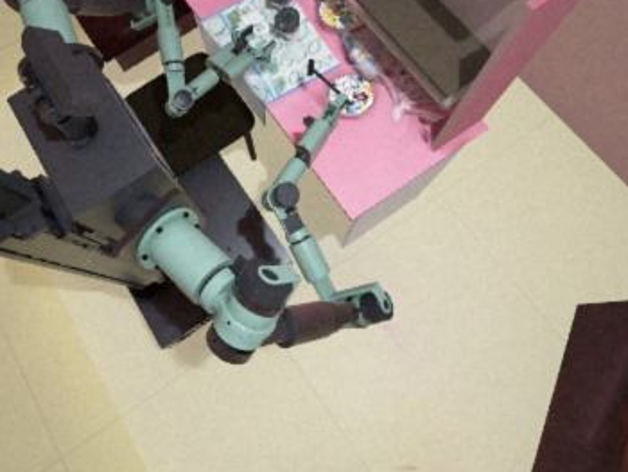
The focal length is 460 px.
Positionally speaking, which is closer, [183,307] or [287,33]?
[287,33]

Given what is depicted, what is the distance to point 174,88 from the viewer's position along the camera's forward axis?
1191mm

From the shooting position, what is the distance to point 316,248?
1060 millimetres

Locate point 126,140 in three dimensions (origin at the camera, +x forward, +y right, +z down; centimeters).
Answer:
(73.5, -31.5, -15.9)

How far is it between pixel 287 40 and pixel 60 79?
981 millimetres

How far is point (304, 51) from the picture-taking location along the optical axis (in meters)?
1.427

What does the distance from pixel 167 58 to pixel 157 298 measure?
908mm

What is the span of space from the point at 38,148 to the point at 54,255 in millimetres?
352

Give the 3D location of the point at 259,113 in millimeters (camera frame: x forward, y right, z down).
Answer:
(1498, -180, -406)

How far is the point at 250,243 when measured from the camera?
174.2 cm

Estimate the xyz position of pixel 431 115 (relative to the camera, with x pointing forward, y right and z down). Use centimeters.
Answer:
(135.5, 34.0, -34.9)

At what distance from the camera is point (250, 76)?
140.4cm

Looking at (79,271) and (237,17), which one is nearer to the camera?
(79,271)

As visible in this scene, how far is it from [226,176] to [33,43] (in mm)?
1207

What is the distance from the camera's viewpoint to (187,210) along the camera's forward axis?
78.1 cm

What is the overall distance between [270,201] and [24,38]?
583 mm

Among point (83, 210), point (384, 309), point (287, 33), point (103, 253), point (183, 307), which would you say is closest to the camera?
point (83, 210)

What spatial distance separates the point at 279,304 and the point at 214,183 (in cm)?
117.4

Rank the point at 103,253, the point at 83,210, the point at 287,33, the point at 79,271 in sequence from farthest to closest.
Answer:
the point at 287,33, the point at 79,271, the point at 103,253, the point at 83,210

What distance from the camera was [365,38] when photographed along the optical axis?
4.423ft

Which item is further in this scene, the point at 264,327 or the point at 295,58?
the point at 295,58

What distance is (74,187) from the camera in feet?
2.354

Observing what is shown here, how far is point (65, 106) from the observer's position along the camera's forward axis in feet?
1.877
